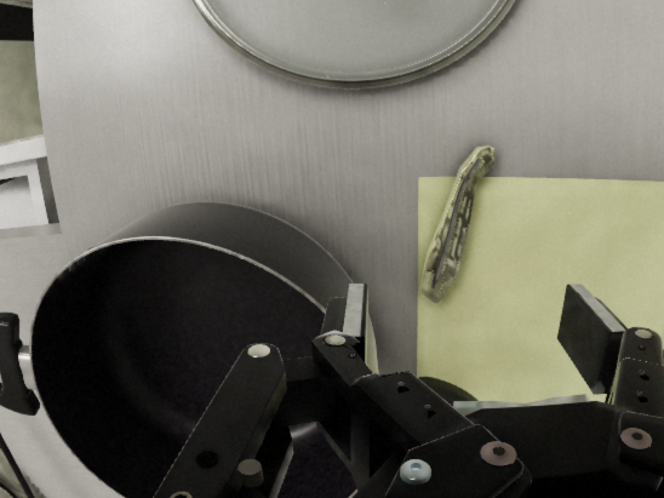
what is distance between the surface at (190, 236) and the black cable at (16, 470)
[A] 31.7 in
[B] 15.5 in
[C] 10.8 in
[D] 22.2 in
[B]
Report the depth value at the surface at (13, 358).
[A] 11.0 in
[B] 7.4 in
[A]
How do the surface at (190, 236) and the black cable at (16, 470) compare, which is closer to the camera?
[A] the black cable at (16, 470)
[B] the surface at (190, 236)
[B]
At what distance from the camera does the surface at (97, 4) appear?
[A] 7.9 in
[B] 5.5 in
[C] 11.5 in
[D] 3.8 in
[C]
